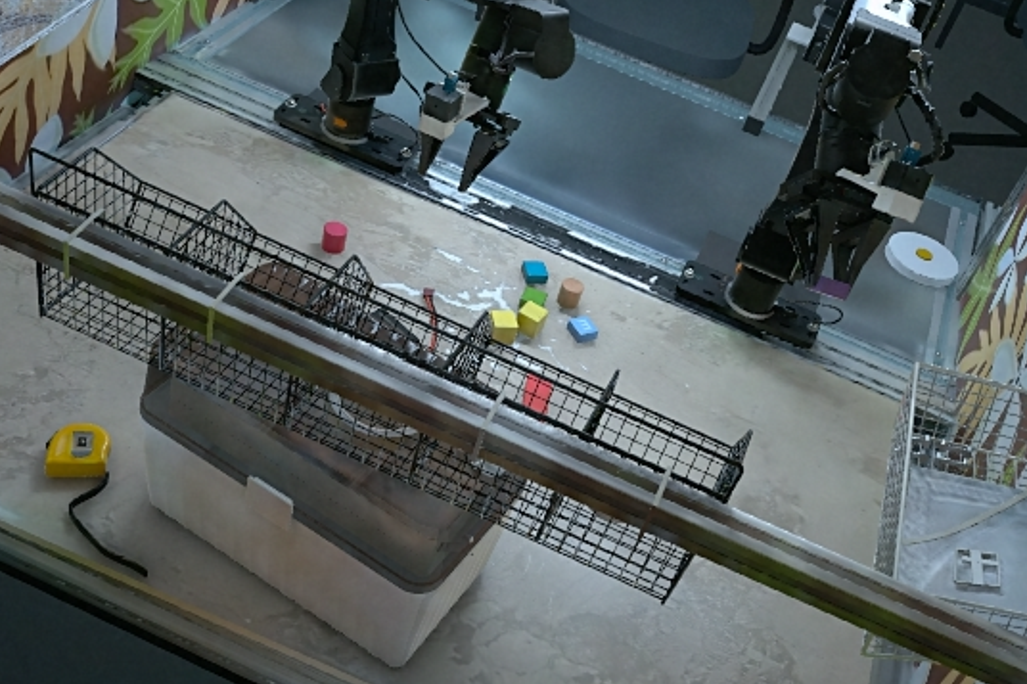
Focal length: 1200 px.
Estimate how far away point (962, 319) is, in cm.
173.8
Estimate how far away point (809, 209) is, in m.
1.112
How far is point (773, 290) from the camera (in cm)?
158.0
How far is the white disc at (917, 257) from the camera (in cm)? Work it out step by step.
Real size ≈ 10.6 cm
Edge pixels: (889, 243), (953, 275)
Apparent size = √((953 − 889)² + (275 − 243)²) = 72 px
Distance from the camera = focal length × real size ÷ apparent size = 1200 × 10.6 ÷ 72 = 176.7 cm
